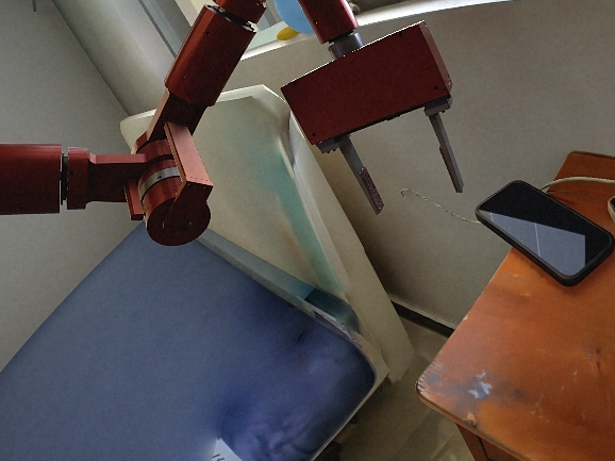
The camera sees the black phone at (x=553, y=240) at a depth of 36.7 cm.
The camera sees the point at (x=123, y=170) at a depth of 35.5 cm.
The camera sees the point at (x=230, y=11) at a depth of 32.0 cm.
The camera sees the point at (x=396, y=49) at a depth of 33.9 cm.
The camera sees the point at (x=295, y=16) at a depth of 69.6 cm.
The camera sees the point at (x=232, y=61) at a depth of 35.4 cm.
